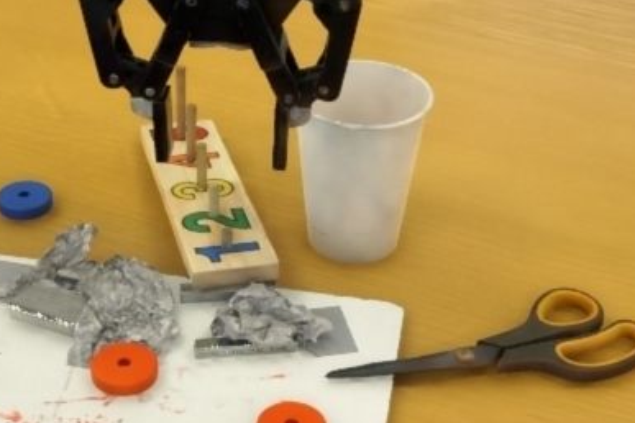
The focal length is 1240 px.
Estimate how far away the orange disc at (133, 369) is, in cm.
67.5
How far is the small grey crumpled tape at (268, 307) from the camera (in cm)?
73.7
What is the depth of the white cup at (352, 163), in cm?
79.8
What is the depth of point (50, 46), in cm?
104.3
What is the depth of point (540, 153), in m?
0.93
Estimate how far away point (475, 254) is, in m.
0.82
